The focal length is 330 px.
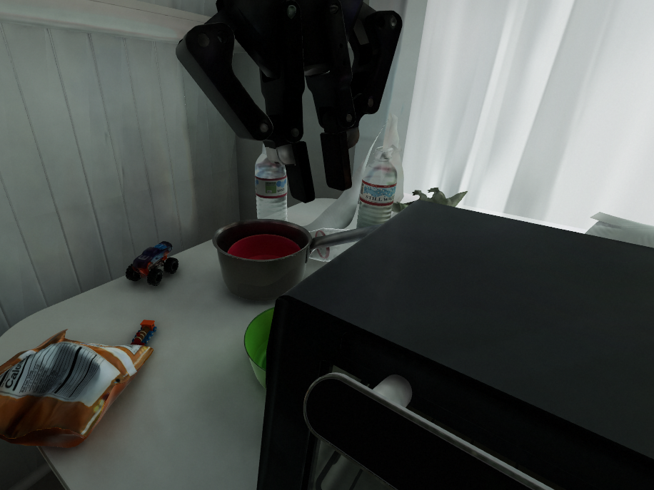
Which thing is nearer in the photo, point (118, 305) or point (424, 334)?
point (424, 334)

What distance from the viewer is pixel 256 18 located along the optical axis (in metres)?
0.158

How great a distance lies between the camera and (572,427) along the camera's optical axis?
0.109 m

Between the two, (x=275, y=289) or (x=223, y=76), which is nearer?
(x=223, y=76)

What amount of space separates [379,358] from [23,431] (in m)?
0.330

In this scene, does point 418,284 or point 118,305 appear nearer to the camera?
point 418,284

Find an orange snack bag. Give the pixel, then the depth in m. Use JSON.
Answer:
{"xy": [24, 408], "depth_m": 0.274}

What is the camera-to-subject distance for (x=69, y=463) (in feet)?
0.872

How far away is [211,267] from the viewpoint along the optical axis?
22.44 inches

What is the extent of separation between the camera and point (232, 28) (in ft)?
0.519

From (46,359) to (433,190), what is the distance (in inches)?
28.83

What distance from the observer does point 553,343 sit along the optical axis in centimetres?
14.2

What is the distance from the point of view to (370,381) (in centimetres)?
14.3

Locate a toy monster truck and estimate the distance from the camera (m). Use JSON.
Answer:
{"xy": [138, 267], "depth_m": 0.492}

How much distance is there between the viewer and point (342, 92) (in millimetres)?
193

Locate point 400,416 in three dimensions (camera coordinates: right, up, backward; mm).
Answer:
(21, -50, -98)

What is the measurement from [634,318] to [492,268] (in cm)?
6.0

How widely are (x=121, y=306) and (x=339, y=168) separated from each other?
0.414 metres

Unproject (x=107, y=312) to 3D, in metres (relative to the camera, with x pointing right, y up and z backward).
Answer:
(-0.312, -0.095, -0.442)
